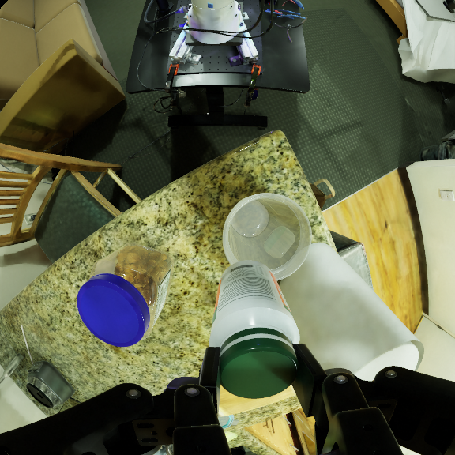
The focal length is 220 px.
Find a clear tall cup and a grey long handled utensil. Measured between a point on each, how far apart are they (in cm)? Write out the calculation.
Clear tall cup: pixel (250, 230), depth ~ 41.9 cm
Grey long handled utensil: pixel (20, 358), depth ~ 45.3 cm
Difference across the image ~ 98.7 cm
Depth difference = 45.3 - 41.9 = 3.4 cm
Straight-line distance = sqrt(difference across the image**2 + depth difference**2) = sqrt(98.7**2 + 3.4**2) = 98.8 cm
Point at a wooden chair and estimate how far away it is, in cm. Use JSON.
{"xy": [73, 213], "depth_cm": 71.7}
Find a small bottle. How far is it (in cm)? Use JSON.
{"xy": [242, 293], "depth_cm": 12.2}
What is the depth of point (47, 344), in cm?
46.1
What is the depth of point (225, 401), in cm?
61.6
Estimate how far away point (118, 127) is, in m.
1.26
